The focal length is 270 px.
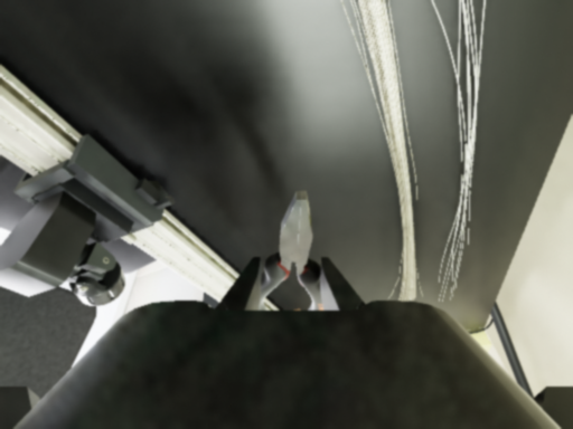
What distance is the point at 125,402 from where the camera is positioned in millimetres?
20

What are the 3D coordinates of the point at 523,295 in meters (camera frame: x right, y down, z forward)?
(0.414, 0.142, 0.481)

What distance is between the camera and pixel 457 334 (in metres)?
0.028

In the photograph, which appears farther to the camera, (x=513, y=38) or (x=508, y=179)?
(x=508, y=179)

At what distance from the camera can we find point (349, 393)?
0.021 meters

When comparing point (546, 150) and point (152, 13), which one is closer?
point (152, 13)

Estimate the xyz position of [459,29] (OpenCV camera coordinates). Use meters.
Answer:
(0.102, -0.109, 0.162)

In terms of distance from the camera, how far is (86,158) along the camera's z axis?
0.571 feet

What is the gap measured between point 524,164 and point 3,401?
351 mm

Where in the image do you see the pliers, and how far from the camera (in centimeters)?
(291, 241), 11.4 centimeters

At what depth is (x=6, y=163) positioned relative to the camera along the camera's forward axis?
0.598 meters

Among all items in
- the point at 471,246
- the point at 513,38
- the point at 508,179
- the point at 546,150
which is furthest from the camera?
the point at 471,246

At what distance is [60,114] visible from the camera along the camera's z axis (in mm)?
187

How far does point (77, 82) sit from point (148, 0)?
2.79 inches

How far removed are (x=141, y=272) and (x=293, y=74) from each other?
1.663 m

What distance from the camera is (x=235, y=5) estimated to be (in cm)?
15.0

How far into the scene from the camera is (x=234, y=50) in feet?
0.545

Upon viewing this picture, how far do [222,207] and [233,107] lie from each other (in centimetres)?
10.2
